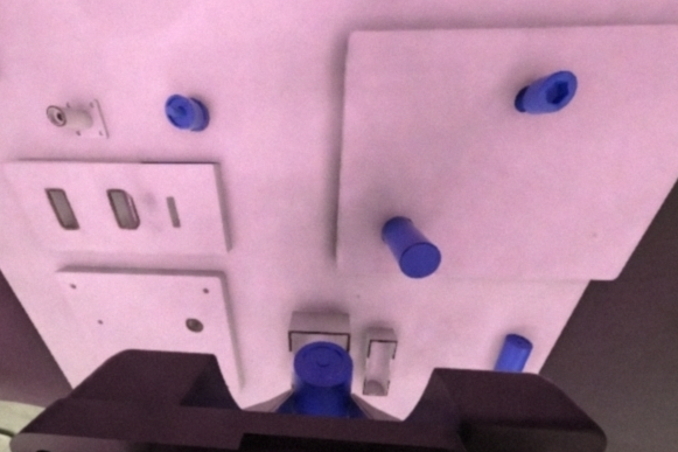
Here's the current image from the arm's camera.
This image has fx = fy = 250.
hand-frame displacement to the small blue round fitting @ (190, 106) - 2.3 inches to the left; 5.9 inches up; 0.8 inches forward
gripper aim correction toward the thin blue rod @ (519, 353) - 5.0 inches to the right; 0.5 inches up
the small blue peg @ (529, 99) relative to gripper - 3.0 inches to the right; 5.8 inches up; 0.5 inches forward
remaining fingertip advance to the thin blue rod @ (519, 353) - 1.2 inches
